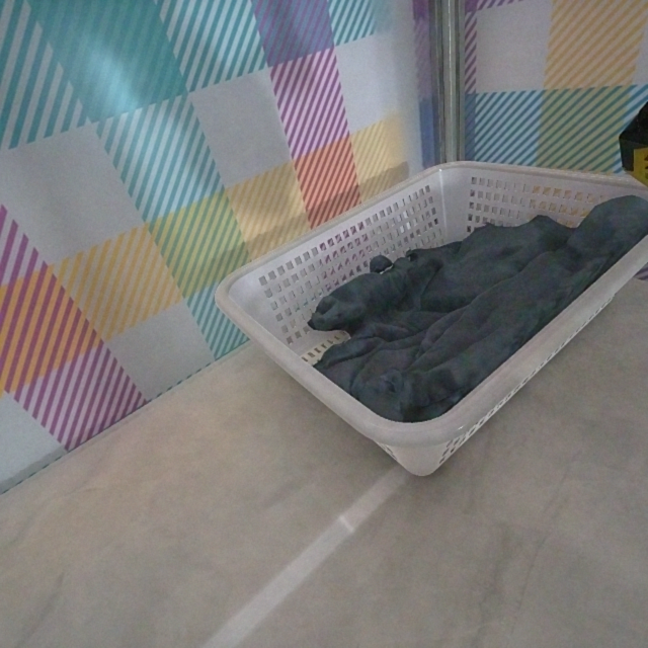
Operator: how far apart point column 198, row 550 and the white plastic basket @ column 438, row 434
Robot: approximately 20.3cm
Operator: how far between point column 479, row 213 and point column 303, row 210
Robot: approximately 21.3cm
Operator: From the camera, how far is the white plastic basket @ column 438, row 434?
Robot: approximately 19.2cm
Operator: Compare the depth of point column 641, row 147 and point column 242, row 521. Which is farther?
Robot: point column 242, row 521
Operator: i need the depth for point column 303, row 210
Robot: approximately 47.1cm
